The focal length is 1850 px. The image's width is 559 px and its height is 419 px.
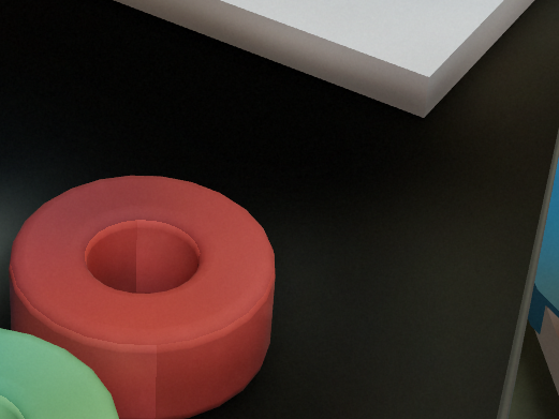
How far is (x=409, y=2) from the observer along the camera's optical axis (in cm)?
30.6

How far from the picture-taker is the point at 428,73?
290mm

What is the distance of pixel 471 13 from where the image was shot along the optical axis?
0.305 meters

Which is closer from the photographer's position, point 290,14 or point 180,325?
point 180,325

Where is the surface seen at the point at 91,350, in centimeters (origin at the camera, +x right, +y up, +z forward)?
(-2.3, -1.8, 22.8)

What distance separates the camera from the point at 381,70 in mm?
293

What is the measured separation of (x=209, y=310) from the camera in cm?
23.1

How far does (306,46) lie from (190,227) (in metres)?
0.064

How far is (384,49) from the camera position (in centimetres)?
29.5

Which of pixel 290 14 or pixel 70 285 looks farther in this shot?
pixel 290 14

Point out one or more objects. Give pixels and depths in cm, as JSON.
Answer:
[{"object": "red ring", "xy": [201, 274], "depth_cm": 23.7}]

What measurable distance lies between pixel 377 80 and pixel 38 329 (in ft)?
0.281

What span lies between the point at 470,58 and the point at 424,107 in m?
0.016

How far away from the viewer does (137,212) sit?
0.246 metres

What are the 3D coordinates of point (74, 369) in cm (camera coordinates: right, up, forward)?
(-2.5, -1.9, 22.1)

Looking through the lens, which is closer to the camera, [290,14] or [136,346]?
[136,346]

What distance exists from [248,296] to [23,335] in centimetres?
2.9

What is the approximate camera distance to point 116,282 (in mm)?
251
